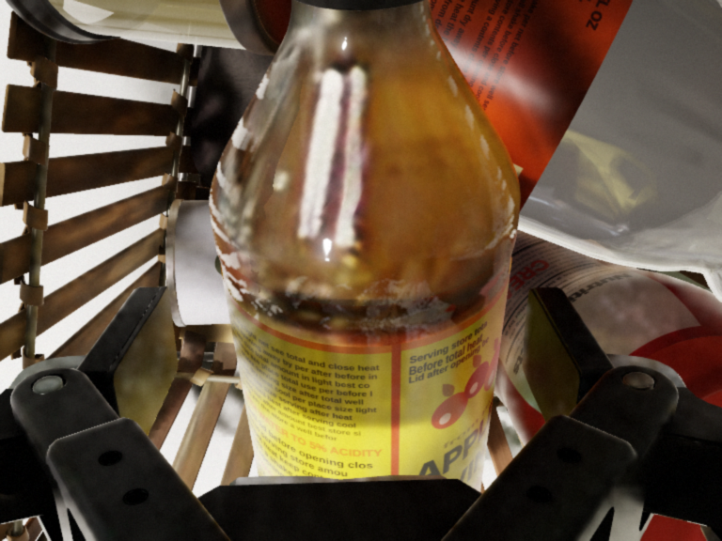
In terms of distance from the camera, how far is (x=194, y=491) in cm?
29.8

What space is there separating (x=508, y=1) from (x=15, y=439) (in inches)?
5.45

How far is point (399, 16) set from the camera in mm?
126

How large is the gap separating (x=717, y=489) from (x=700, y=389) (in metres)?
0.06

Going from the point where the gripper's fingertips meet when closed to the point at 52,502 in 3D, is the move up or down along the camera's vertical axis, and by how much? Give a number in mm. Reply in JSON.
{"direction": "down", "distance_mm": 30}

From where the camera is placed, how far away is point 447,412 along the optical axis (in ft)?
0.54

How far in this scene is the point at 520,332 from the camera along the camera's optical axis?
0.706 feet

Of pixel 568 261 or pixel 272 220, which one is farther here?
pixel 568 261

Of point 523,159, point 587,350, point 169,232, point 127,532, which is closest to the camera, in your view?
point 127,532

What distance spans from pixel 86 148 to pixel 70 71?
0.03 m

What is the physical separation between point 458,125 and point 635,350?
0.08 meters

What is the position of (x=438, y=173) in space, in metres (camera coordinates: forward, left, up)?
(0.133, -0.015, 0.018)

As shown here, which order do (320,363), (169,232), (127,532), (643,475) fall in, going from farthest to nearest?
(169,232) → (320,363) → (643,475) → (127,532)

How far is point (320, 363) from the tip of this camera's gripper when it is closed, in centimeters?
2.4

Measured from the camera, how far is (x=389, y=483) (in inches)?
3.76

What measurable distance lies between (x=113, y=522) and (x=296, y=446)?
0.305 feet

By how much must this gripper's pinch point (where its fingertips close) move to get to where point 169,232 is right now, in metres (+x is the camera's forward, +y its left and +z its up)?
(0.048, 0.056, 0.019)

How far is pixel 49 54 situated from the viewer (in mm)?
156

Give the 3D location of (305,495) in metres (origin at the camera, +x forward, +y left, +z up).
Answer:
(0.093, 0.007, -0.030)

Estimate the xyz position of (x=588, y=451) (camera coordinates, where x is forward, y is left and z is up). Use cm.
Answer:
(9.1, -2.9, -2.3)

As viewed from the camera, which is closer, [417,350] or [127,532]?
[127,532]

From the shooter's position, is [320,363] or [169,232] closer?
[320,363]

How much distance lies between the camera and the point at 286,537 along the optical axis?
8.6 cm

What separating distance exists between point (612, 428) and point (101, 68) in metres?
0.15

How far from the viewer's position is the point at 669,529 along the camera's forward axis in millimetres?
178

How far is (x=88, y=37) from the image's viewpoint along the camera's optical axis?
0.15 m

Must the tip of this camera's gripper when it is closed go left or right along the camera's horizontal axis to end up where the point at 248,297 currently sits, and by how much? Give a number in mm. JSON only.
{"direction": "left", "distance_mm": 21}
